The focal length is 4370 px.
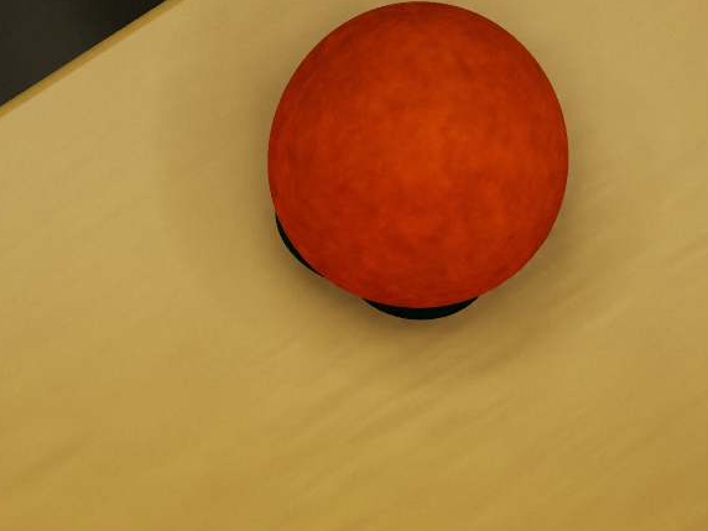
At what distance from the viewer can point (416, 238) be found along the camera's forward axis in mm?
669

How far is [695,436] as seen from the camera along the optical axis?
2.279 feet

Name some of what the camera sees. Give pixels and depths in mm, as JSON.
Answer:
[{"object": "red ball", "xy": [440, 189], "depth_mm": 664}]

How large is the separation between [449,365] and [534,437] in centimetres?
1.8

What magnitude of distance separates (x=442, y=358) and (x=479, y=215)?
37 millimetres

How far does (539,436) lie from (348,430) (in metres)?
0.030

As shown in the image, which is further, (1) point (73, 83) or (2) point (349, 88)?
(1) point (73, 83)

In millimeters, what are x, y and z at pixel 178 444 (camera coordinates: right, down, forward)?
(-28, 28, 691)

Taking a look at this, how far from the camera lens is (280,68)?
711 mm

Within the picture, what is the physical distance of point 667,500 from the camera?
0.691 m

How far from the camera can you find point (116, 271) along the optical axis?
699 millimetres

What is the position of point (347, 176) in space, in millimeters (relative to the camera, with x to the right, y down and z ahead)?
(-1, -14, 667)

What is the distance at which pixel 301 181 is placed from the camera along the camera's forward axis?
2.209ft

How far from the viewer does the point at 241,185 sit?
70.5cm

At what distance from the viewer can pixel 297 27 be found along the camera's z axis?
2.342 ft

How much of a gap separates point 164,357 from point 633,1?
0.322ft
